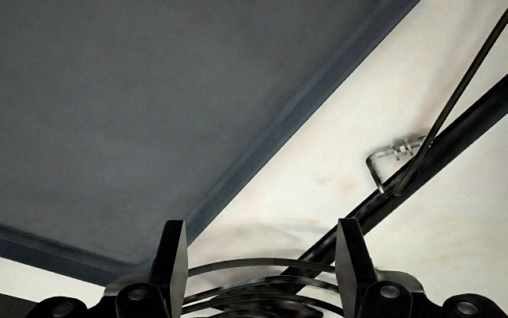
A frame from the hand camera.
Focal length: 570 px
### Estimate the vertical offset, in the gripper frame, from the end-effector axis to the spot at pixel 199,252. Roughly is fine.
0.19 metres down

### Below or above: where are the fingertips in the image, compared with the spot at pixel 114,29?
below

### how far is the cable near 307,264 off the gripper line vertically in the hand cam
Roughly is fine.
0.19 metres down

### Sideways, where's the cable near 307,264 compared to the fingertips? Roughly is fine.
0.04 metres to the right

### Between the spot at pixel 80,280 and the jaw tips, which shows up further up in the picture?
the jaw tips

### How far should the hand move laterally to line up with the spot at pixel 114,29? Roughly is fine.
0.09 metres to the left

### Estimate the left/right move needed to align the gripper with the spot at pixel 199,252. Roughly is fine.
0.05 metres to the left

